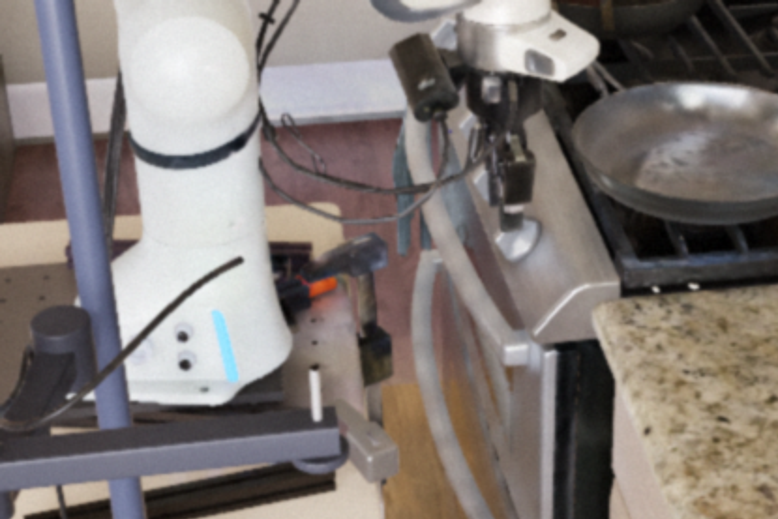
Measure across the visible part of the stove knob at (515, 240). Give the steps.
Real span ≈ 4.9 cm
Endpoints: (501, 251), (541, 224)
Span in the image = √((541 − 501)² + (251 − 224)²) = 48 px
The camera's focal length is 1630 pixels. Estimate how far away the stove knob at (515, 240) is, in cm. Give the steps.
Depth = focal length × real span ÷ span in the image = 1630 × 4.9 ÷ 48 = 166.4 cm
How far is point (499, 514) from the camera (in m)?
1.867
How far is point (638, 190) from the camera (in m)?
1.560
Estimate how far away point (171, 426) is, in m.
1.007
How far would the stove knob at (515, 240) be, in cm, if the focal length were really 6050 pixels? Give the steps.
Depth = focal length × real span ÷ span in the image = 6050 × 4.9 ÷ 48 = 617.6 cm
